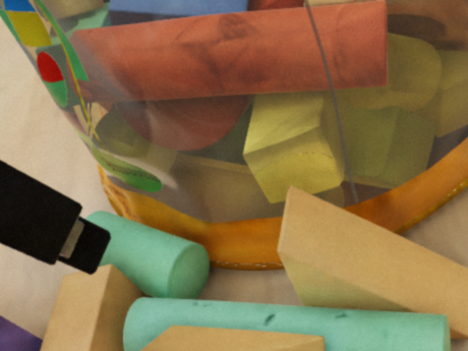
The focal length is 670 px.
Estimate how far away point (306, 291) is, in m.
0.316
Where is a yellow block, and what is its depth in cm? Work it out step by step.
Location: (311, 179)
Opposite edges: (260, 186), (334, 165)
Span in the image = sqrt((334 - 260)**2 + (186 - 165)**2) = 77 px
Actual span ~ 3.7 cm
Depth = focal length * actual span / span in the image = 670 * 3.7 / 77 = 32.2 cm
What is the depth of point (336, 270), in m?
0.301
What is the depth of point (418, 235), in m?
0.357
